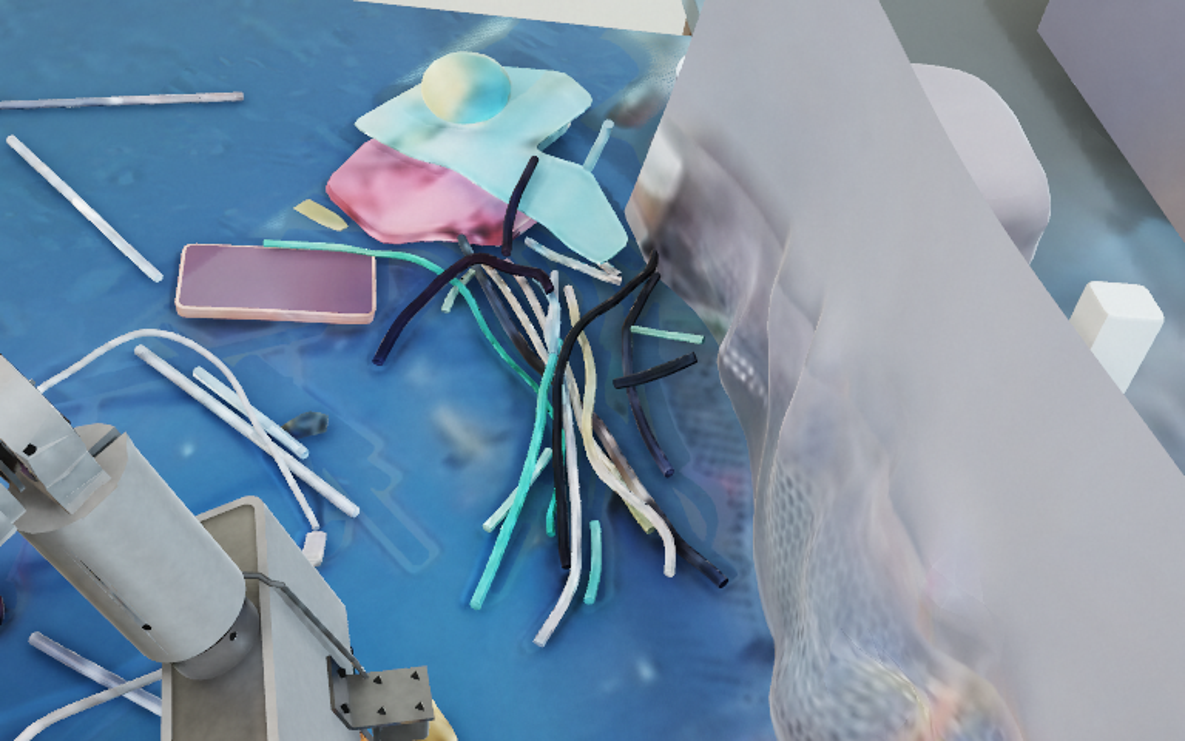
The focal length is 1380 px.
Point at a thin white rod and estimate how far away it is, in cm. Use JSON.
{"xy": [187, 383], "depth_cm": 87.0}
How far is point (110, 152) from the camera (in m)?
1.06
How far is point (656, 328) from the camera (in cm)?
100.4
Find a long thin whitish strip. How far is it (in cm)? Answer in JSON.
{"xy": [568, 433], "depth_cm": 87.5}
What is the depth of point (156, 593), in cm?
48.4
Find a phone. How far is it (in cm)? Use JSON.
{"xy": [204, 278], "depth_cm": 94.7}
